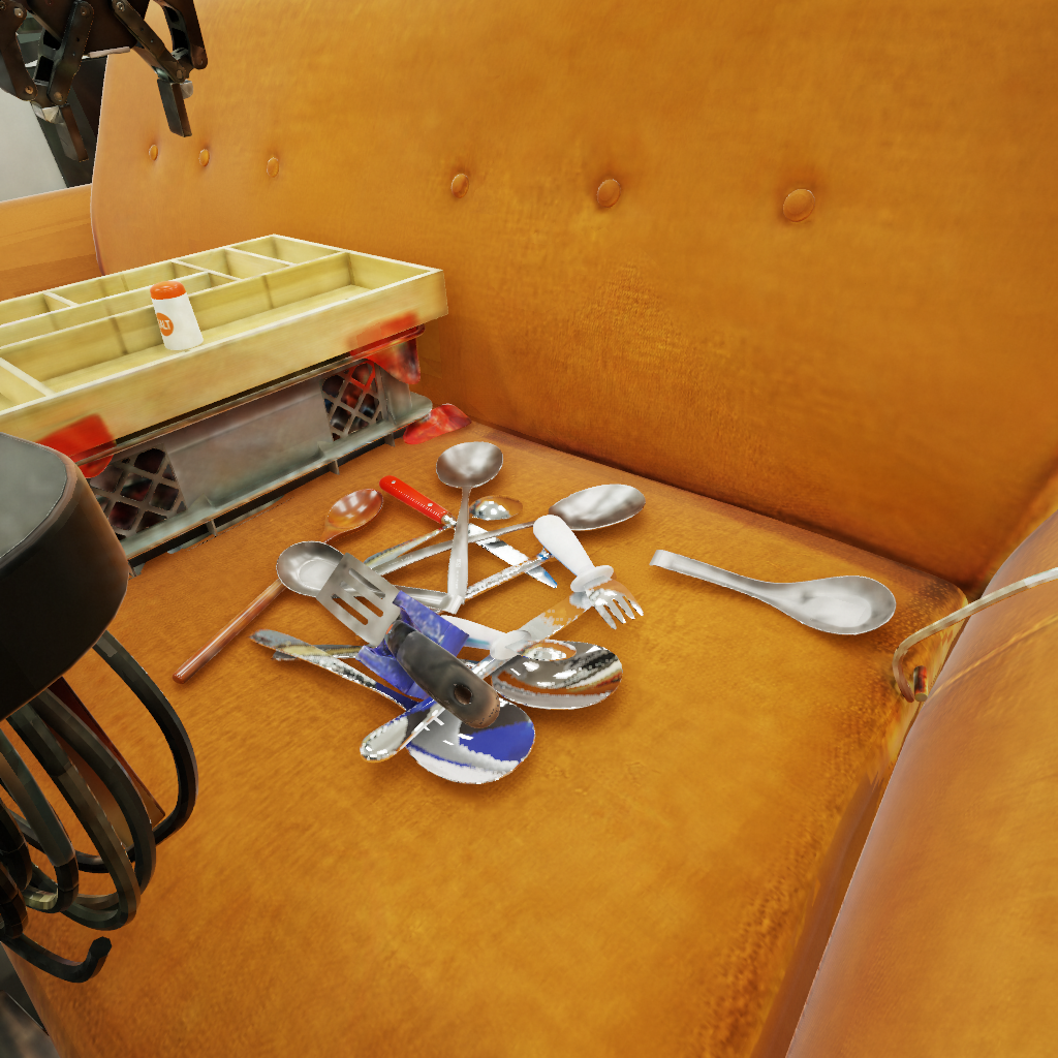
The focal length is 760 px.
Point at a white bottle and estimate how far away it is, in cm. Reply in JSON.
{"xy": [173, 305], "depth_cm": 66.8}
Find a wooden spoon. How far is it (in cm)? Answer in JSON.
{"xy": [349, 516], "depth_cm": 65.1}
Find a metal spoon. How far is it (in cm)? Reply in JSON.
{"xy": [842, 611], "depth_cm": 49.6}
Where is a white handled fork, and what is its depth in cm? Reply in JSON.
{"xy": [589, 577], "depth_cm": 52.3}
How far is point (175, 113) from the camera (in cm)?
59.5
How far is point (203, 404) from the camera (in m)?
0.60
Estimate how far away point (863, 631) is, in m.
0.47
